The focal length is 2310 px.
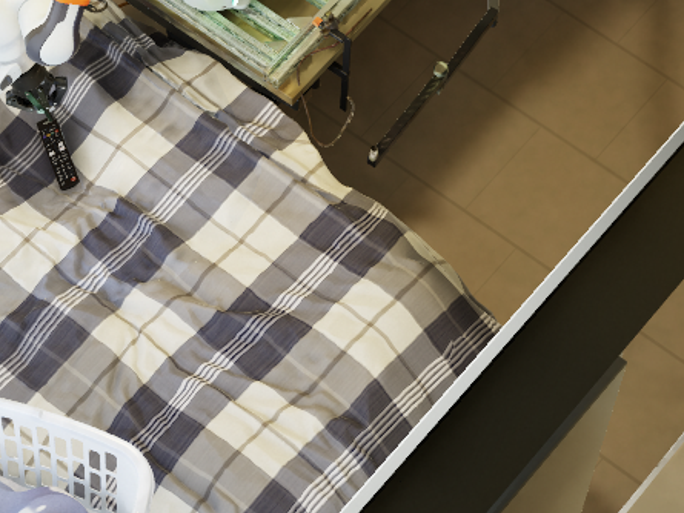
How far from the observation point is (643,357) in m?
5.168

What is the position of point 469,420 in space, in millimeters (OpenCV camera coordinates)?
(156, 201, 2830)

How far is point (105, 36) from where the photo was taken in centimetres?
470.7

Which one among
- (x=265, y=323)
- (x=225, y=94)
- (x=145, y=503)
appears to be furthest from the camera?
(x=225, y=94)

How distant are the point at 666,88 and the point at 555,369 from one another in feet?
9.070

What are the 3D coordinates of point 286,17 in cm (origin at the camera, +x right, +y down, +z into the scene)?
(-11.3, -48.8, 470.6)

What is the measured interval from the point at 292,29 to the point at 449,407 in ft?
6.538

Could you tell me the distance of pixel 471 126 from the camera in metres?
5.458

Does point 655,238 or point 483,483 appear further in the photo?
point 655,238

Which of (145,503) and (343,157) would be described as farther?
(343,157)

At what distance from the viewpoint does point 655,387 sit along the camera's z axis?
513.1 cm

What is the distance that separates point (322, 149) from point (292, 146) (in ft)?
2.672

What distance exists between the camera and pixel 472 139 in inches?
214.23

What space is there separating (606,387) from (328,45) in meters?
1.942

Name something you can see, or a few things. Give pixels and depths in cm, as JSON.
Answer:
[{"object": "black remote control", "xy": [59, 157], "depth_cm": 456.3}]

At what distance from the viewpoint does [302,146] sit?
15.078 feet

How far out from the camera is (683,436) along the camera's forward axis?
466.0 centimetres

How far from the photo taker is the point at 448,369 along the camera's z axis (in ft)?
14.477
